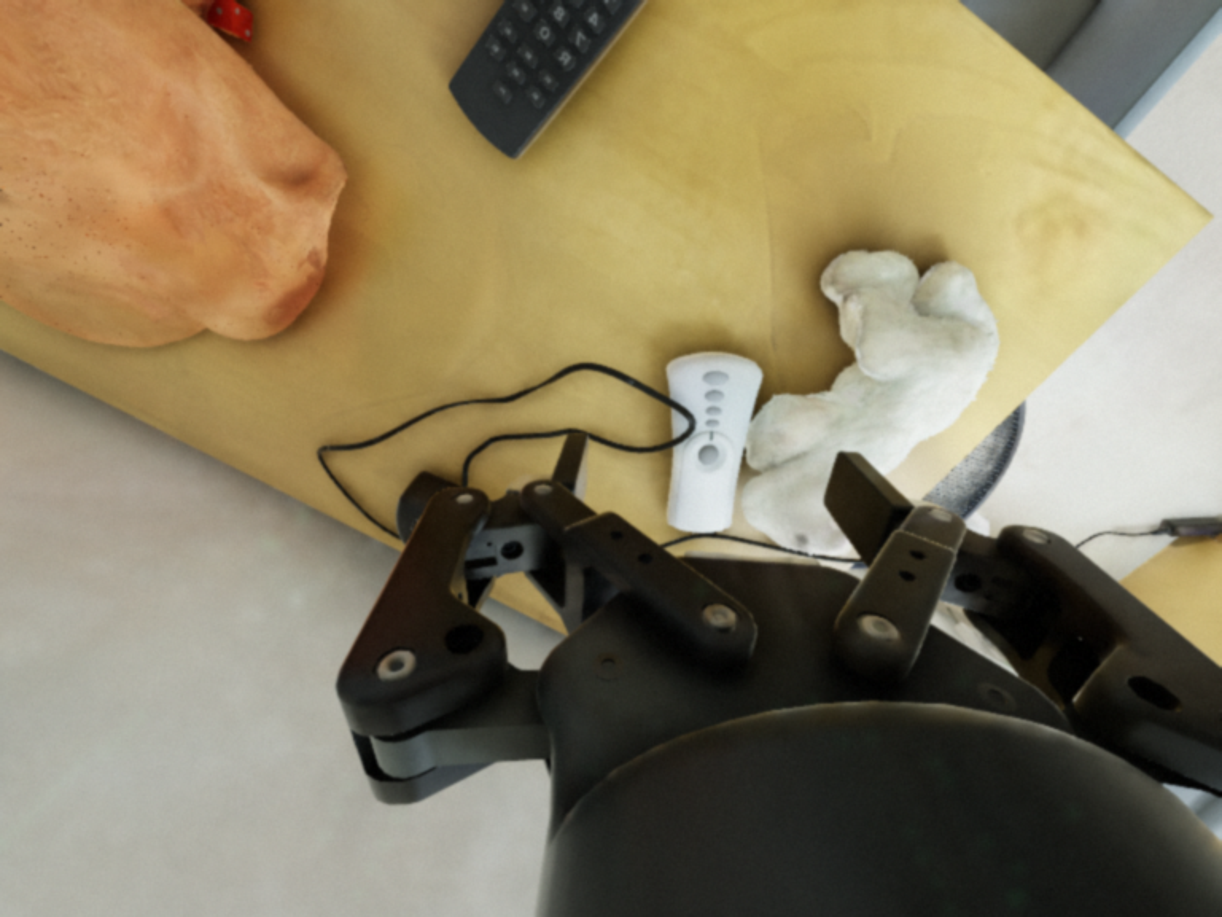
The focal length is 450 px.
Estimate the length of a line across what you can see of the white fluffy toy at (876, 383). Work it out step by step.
Actual span: about 18.7 cm
Edges: (796, 550), (935, 264)
Apparent span = sqrt((935 - 796)^2 + (550 - 264)^2) = 318 px
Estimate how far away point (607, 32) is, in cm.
22.8
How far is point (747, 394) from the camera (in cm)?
28.9
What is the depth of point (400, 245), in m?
0.300
